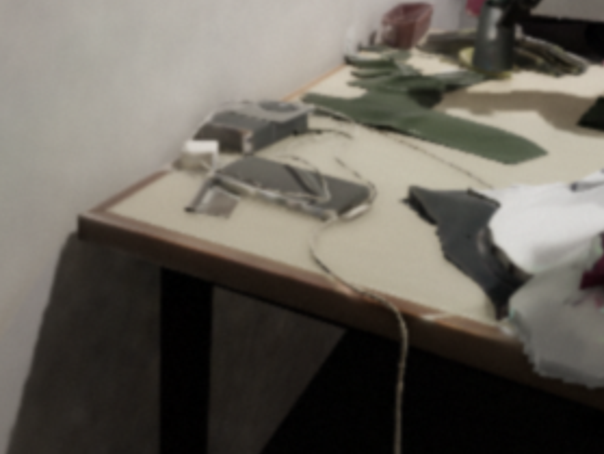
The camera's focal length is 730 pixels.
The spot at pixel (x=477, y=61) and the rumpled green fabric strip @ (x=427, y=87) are 9.9 centimeters apart.
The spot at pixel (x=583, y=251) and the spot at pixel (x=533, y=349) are 12.9 centimeters apart.
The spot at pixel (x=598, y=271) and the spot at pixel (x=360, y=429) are 105.6 centimeters apart.
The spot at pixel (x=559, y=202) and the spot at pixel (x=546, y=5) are 91.5 centimeters apart.
